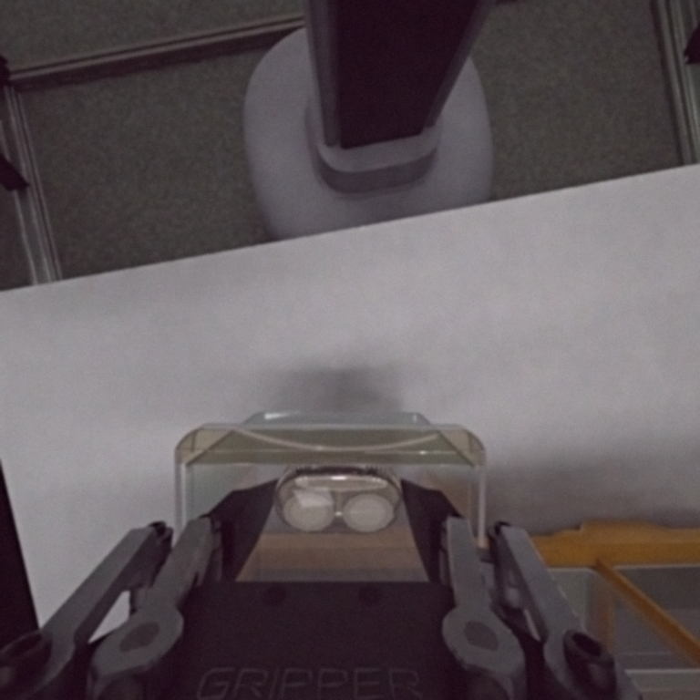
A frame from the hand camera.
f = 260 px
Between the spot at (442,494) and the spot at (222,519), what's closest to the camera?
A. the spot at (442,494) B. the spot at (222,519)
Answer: B
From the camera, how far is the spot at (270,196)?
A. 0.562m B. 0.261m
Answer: A
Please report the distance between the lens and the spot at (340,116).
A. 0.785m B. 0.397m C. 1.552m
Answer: B
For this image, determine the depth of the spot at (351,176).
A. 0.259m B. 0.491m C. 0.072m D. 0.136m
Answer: B
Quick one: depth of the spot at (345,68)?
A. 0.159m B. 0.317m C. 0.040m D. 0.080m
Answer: B
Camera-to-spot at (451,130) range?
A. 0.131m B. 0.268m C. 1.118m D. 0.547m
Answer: D
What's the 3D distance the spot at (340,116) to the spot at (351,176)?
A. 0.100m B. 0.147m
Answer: A
